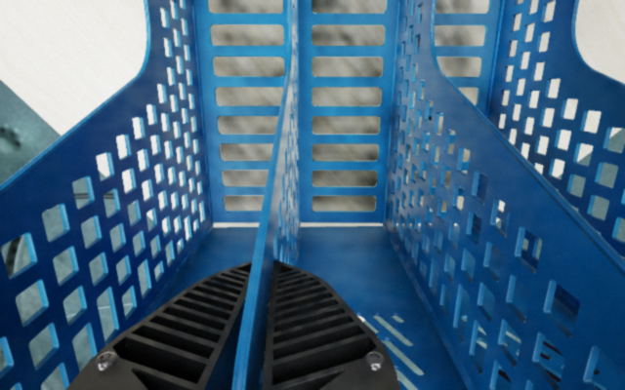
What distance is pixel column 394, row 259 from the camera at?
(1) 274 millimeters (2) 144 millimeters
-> (1) 274 millimeters
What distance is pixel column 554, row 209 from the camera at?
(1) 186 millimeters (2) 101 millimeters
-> (2) 101 millimeters
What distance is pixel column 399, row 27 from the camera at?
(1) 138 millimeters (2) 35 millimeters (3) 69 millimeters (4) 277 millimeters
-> (4) 277 millimeters
